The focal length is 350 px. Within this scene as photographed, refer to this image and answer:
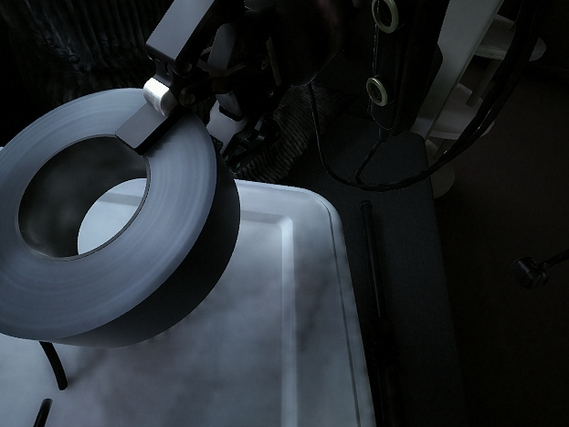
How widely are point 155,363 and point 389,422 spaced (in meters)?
0.259

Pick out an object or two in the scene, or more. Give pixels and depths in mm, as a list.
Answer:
- black rod (381, 345): 418 mm
- dark grey roll (31, 245): 188 mm

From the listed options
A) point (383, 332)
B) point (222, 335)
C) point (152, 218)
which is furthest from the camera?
point (383, 332)

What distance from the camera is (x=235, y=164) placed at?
10.64 inches

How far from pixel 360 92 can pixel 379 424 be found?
0.714m

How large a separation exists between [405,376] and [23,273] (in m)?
0.412

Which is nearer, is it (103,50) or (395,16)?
(395,16)

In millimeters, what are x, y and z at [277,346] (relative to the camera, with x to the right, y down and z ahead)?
(-6, 100, 262)

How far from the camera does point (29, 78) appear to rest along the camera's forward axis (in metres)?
0.391

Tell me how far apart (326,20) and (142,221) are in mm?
173

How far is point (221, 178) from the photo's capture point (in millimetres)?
193

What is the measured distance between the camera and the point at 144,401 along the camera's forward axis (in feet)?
0.740

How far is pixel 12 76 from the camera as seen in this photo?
1.429ft

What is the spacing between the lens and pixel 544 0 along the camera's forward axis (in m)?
0.212

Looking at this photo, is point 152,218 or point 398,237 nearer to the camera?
point 152,218

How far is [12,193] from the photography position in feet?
0.663

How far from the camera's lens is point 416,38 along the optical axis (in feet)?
0.675

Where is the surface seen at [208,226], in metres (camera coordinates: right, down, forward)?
(-0.039, 0.006, 0.178)
